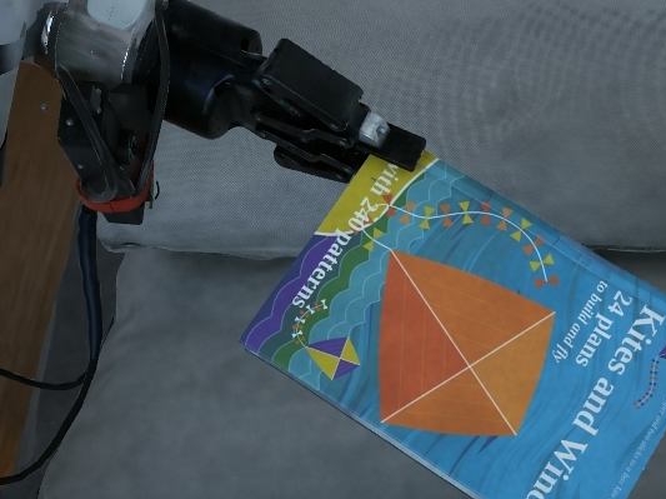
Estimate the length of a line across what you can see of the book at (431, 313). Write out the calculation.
True span ≈ 23.2 cm
Edges: (309, 240), (655, 448)
Apparent span = √((655 − 309)² + (448 − 240)²) = 404 px
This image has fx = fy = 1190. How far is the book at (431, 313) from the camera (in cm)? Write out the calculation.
Depth = focal length × true span ÷ apparent span = 1190 × 23.2 ÷ 404 = 68.3 cm
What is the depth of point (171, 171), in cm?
100.8
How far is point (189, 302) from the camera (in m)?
1.09
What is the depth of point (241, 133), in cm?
101.1
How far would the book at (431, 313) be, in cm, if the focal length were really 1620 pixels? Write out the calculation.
Depth = focal length × true span ÷ apparent span = 1620 × 23.2 ÷ 404 = 93.0 cm
